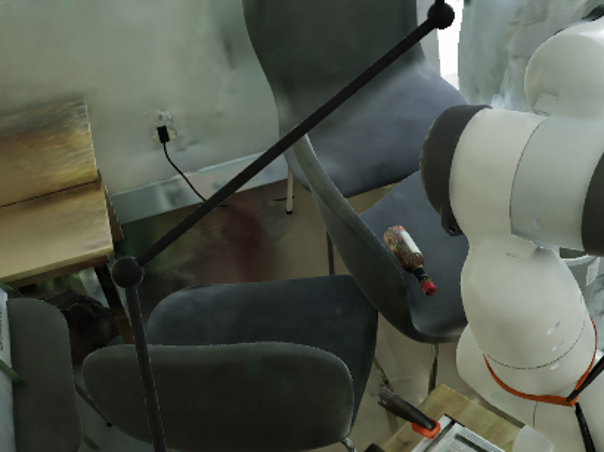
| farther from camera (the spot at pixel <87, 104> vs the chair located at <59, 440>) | the spot at pixel <87, 104> |
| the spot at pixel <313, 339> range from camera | 2.15 m |
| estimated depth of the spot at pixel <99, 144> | 2.95 m |
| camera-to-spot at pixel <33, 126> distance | 2.76 m |
